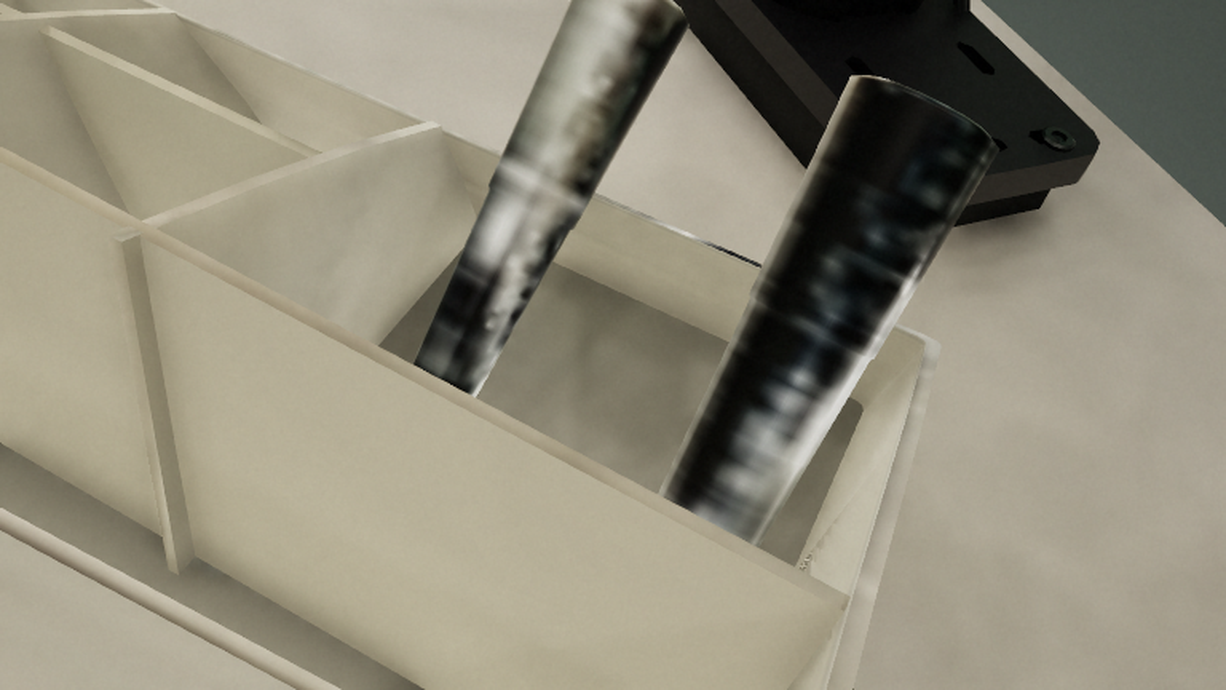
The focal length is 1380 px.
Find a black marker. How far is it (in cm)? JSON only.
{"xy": [861, 232], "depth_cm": 22.8}
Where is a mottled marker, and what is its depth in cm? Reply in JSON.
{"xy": [564, 118], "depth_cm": 24.2}
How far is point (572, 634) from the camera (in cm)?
20.0
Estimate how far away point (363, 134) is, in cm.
30.0
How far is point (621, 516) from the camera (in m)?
0.17
